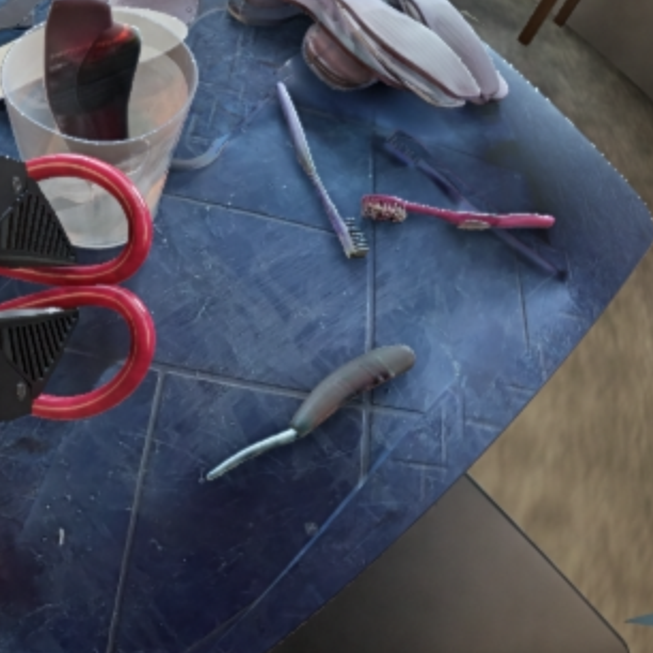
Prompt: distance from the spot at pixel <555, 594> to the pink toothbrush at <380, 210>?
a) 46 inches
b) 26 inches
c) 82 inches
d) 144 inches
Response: b

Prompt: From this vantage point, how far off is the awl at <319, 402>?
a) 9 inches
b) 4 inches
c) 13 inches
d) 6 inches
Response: c

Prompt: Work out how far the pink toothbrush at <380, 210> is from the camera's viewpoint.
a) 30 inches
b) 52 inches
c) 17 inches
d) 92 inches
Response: c

